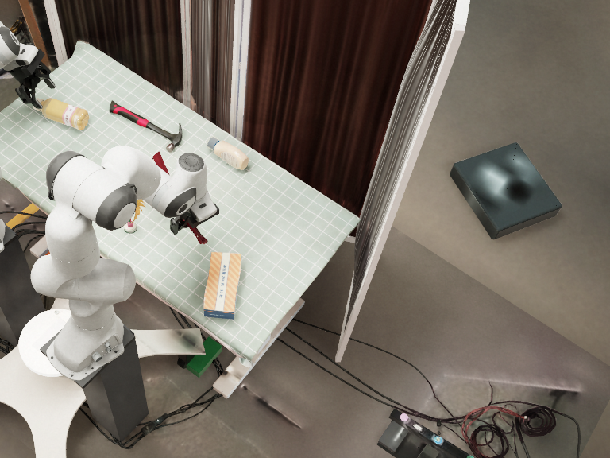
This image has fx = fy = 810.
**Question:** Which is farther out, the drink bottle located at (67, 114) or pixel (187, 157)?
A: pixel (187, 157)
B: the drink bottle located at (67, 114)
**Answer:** B

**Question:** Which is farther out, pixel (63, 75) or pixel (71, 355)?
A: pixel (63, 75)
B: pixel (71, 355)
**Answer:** A

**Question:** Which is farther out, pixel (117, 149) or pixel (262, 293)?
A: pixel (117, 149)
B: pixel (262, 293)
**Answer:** B

